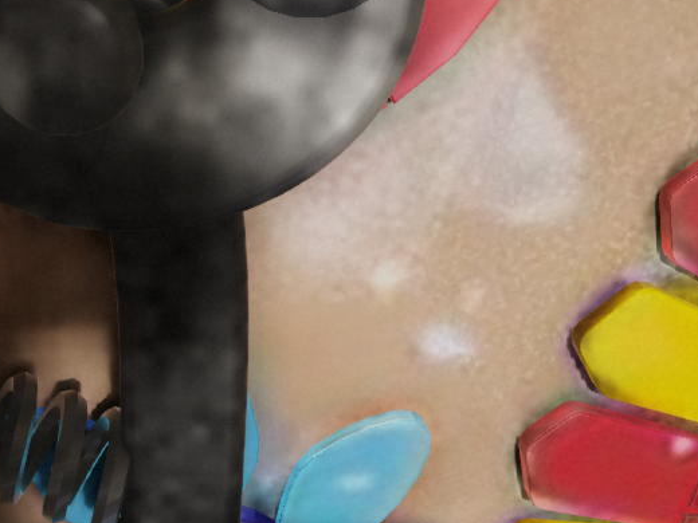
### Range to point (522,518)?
125 millimeters

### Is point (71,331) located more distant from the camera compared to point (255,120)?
yes

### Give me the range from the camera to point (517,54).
108 millimeters

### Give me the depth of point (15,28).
81 millimeters

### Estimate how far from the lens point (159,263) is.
95 millimeters

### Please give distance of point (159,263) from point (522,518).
57 millimeters

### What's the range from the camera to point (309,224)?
111 millimeters

